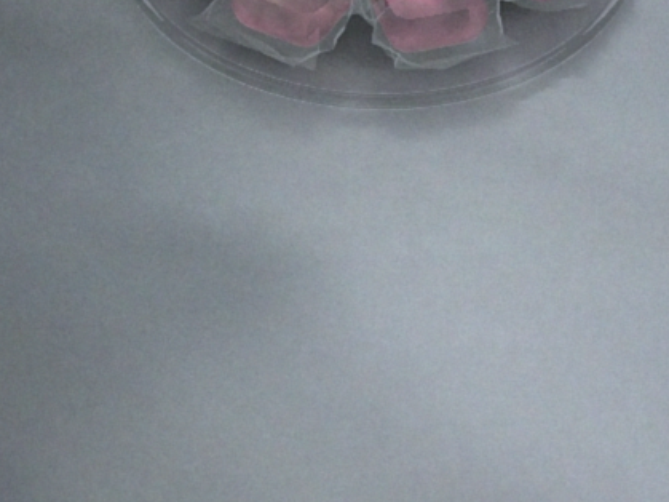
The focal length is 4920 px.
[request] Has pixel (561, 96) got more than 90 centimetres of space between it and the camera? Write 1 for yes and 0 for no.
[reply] 0
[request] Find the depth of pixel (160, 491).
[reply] 54.2 centimetres
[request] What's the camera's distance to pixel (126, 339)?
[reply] 55.8 centimetres
